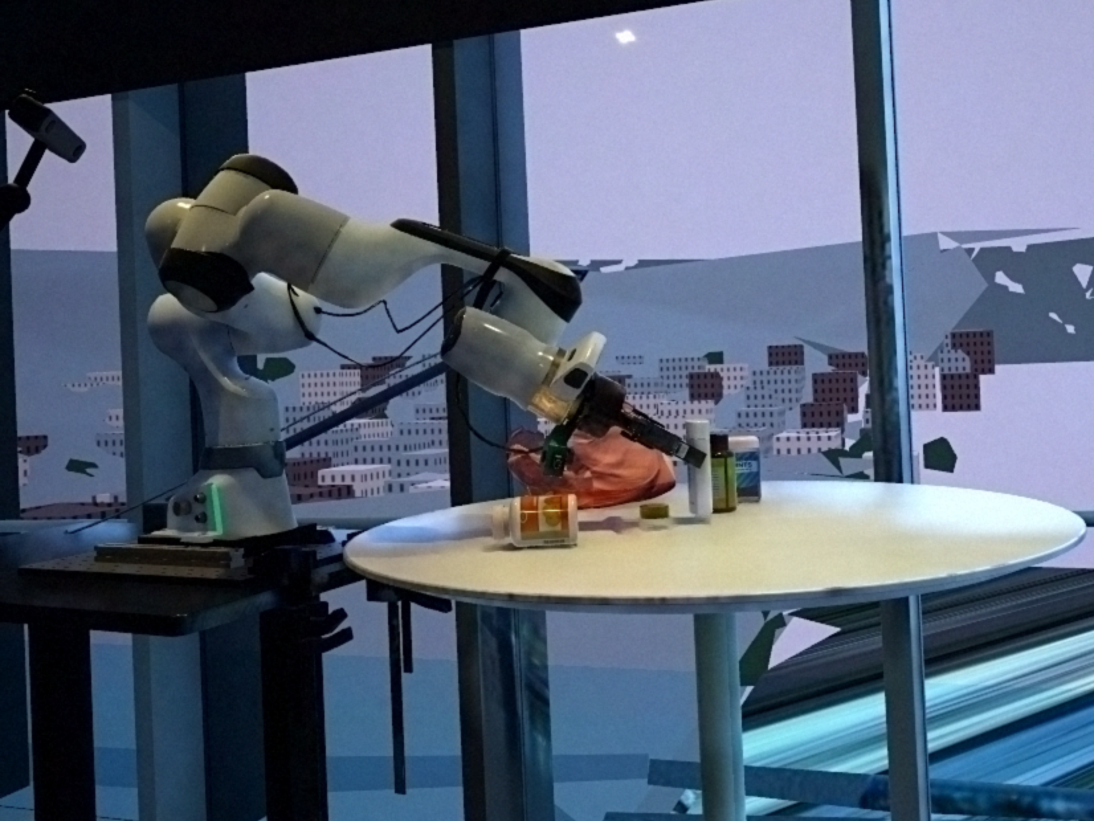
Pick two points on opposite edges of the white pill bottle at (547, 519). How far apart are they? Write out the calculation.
Real size ≈ 8.4 cm
Opposite edges: (503, 522), (577, 518)
Size in the image = sqrt((577 - 503)^2 + (522 - 518)^2) = 74 px
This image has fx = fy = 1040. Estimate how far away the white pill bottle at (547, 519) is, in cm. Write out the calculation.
Depth = focal length * real size / size in the image = 1040 * 8.4 / 74 = 118.1 cm
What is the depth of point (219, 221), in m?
1.29
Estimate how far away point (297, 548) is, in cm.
142.7
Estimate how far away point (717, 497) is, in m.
1.39
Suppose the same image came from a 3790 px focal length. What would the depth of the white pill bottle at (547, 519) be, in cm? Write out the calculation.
Depth = focal length * real size / size in the image = 3790 * 8.4 / 74 = 430.2 cm
